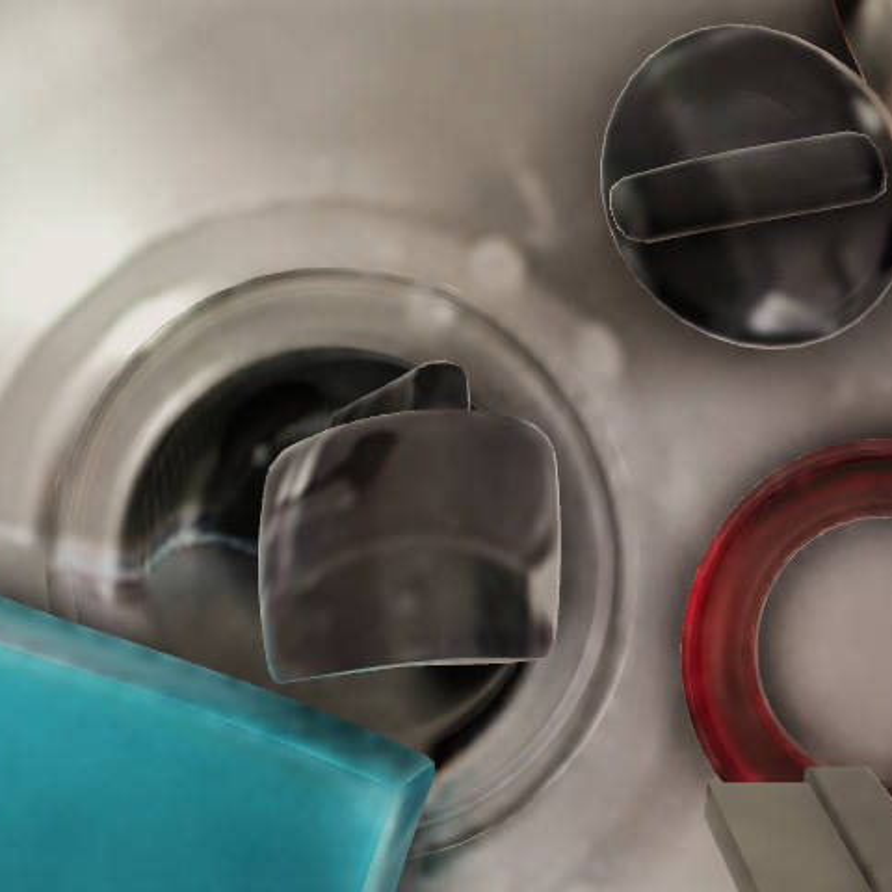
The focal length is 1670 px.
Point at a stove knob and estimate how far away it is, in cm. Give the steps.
Position in the image: (760, 168)
Endpoints: (684, 323), (829, 54)
Size in pixels = sqrt((829 - 684)^2 + (323 - 54)^2) = 306 px
Real size: about 3.6 cm
Depth = focal length * real size / size in pixels = 1670 * 3.6 / 306 = 19.6 cm
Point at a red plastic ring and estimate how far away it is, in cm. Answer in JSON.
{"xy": [720, 610], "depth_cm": 23.3}
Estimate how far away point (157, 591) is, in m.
0.28
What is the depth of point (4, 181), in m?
0.27
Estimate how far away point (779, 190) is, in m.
0.20
